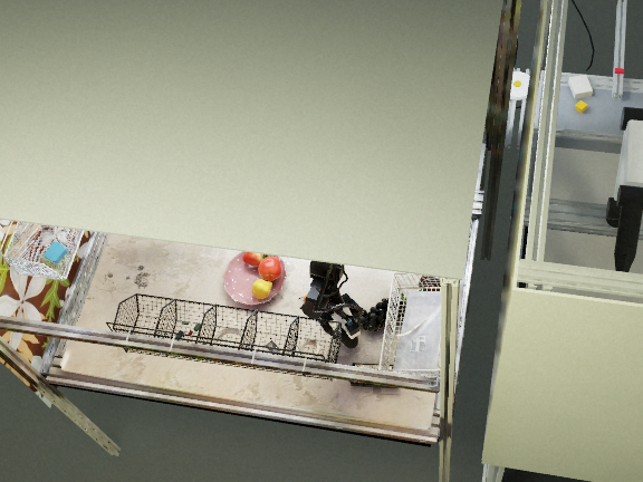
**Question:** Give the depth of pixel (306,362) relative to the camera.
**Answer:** 2.02 meters.

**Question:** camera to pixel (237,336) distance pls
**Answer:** 2.51 meters.

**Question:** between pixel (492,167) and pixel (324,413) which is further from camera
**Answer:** Pixel (492,167).

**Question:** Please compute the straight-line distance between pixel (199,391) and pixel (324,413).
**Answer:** 0.37 meters.

